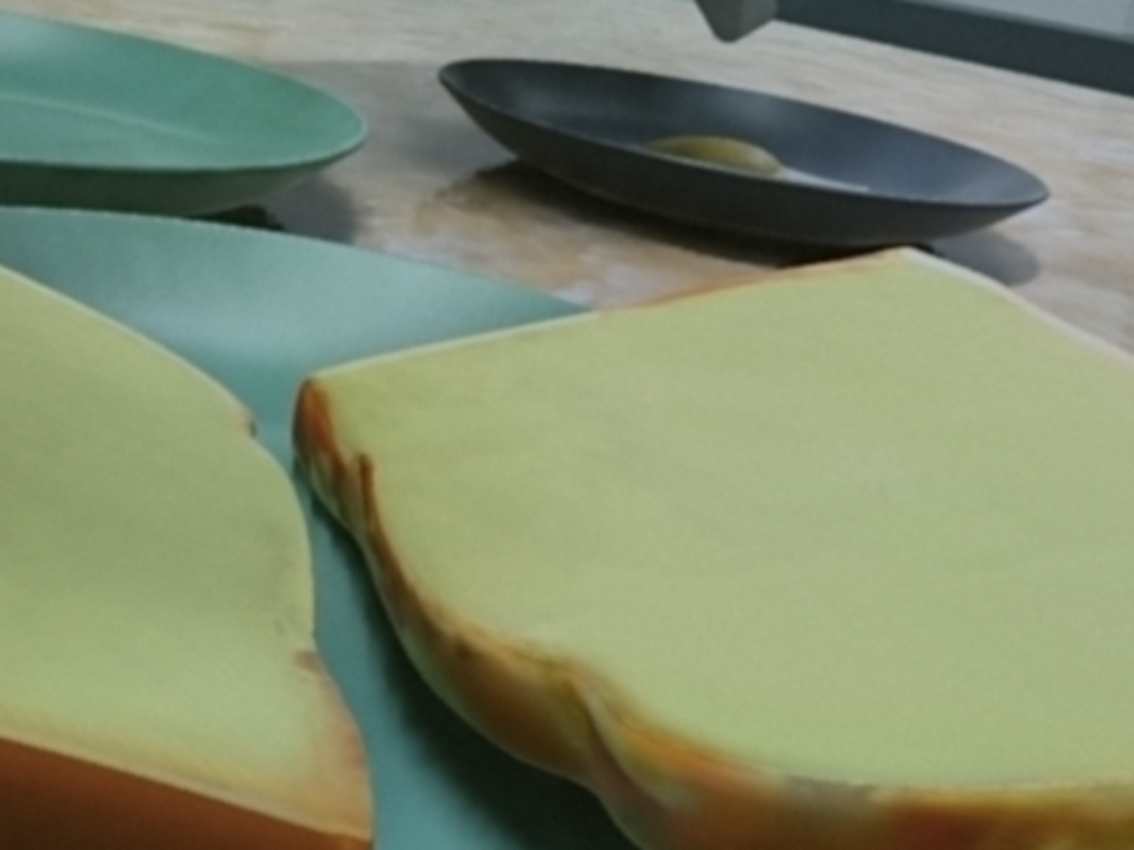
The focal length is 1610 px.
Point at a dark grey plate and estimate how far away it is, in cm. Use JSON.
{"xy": [576, 116], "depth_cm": 53.2}
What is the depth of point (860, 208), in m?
0.396
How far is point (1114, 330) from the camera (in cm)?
39.3
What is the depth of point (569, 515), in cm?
16.2
